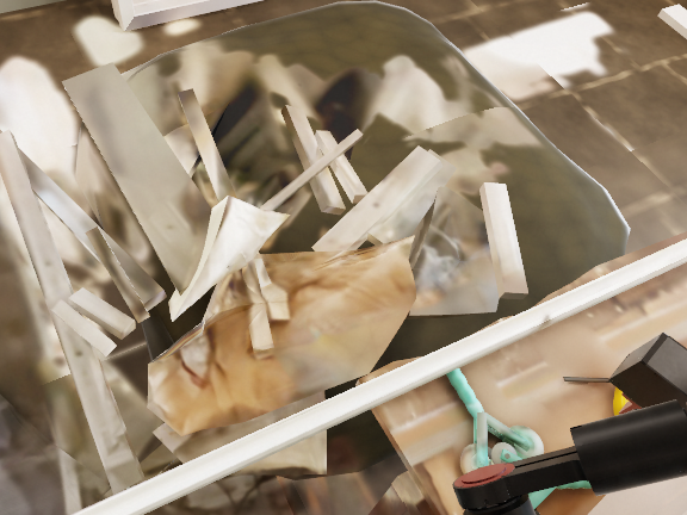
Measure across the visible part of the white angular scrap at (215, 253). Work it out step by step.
Real span ≈ 26.9 cm
Opposite edges: (169, 309), (255, 206)
Apparent span = √((255 − 169)² + (309 − 206)²) = 134 px
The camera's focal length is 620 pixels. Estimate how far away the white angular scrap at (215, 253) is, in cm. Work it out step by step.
Depth = focal length × real span / apparent span = 620 × 26.9 / 134 = 124.5 cm
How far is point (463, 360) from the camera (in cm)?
83.2
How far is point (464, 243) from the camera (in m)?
1.348
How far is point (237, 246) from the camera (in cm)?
123.5
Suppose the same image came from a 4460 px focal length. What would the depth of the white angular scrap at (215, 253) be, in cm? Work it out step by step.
Depth = focal length × real span / apparent span = 4460 × 26.9 / 134 = 895.3 cm
